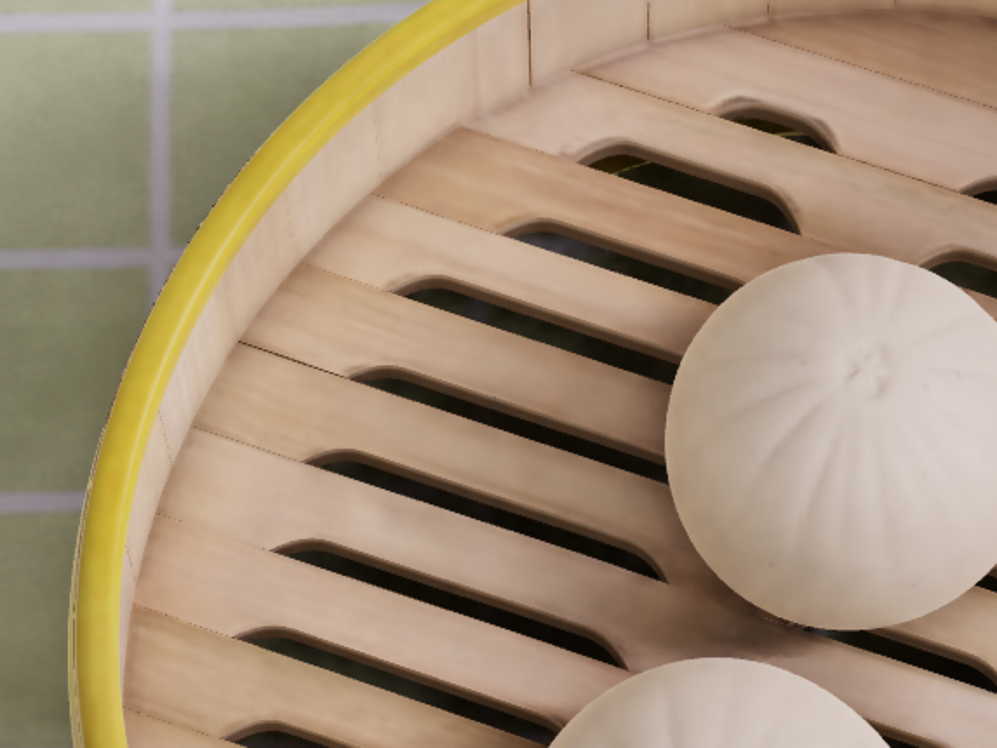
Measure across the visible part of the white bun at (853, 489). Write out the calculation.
Actual size ≈ 5.1 cm
Edge pixels: (853, 253), (853, 629)
Apparent size = 629 − 253 = 376 px
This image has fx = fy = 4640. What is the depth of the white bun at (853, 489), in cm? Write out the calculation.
Depth = focal length × actual size ÷ apparent size = 4640 × 5.1 ÷ 376 = 62.9 cm
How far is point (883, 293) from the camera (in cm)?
62.1
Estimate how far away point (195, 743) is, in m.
0.64
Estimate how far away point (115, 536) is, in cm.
60.4
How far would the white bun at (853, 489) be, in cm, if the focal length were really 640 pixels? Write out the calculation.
Depth = focal length × actual size ÷ apparent size = 640 × 5.1 ÷ 376 = 8.7 cm
